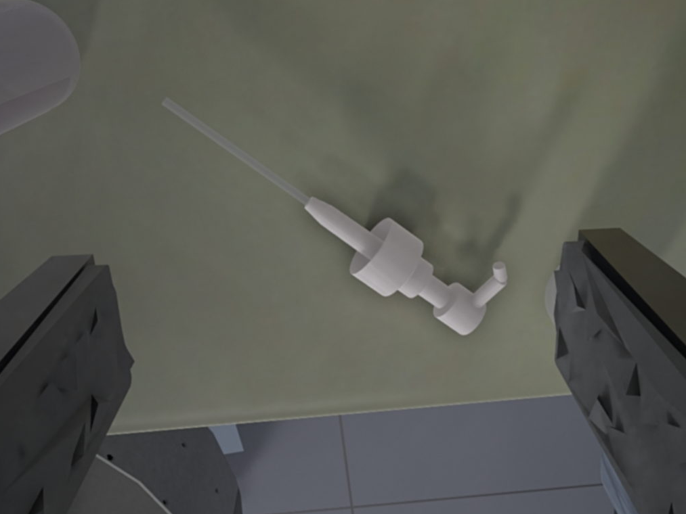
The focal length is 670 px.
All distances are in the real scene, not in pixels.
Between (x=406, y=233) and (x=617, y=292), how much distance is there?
0.185 metres

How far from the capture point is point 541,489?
1.063 metres

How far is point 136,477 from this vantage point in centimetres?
61.4

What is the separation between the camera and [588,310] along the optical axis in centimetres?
6.3

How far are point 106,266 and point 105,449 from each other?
599 millimetres

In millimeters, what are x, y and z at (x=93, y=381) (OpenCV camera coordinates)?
(-24, 12, 65)

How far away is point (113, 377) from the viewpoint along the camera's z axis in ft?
0.227

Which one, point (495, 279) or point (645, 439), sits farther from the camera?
point (495, 279)

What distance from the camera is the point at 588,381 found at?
2.52 inches

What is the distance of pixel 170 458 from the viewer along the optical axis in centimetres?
67.0

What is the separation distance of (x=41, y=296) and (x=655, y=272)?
56mm

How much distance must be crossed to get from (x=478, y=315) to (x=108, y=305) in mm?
198

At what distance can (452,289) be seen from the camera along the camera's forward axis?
0.835 feet

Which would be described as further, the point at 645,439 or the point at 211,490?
the point at 211,490

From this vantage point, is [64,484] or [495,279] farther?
[495,279]

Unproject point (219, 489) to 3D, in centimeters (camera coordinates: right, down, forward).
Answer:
(-13.4, 25.2, 73.4)

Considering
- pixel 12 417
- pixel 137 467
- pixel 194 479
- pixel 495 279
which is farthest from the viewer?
pixel 194 479

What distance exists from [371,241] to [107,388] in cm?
17.9

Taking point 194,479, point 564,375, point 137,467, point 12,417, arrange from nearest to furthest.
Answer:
point 12,417, point 564,375, point 137,467, point 194,479

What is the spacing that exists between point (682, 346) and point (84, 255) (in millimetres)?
57

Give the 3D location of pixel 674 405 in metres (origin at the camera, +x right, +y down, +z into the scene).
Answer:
(0.023, 0.010, 0.047)

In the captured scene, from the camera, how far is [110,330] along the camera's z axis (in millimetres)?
70

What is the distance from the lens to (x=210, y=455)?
0.741 metres
